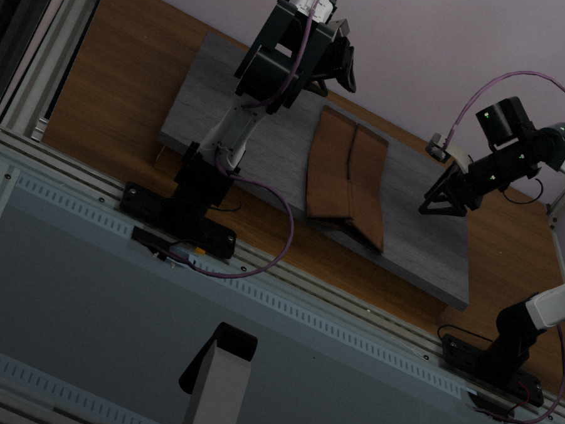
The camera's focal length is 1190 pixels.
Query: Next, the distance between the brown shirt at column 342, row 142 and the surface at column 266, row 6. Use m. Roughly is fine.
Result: 0.5 metres
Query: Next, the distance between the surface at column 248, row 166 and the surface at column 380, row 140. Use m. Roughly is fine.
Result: 0.4 metres
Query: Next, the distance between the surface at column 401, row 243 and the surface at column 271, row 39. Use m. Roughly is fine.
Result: 0.6 metres
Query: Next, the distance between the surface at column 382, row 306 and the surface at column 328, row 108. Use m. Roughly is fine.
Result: 0.5 metres
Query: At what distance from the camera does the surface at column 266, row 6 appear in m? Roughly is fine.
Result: 2.6 metres
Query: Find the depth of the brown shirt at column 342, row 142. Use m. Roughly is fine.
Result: 2.2 metres
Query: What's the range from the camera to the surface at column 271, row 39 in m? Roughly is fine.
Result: 1.6 metres
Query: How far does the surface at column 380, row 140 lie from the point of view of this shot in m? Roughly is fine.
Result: 2.3 metres
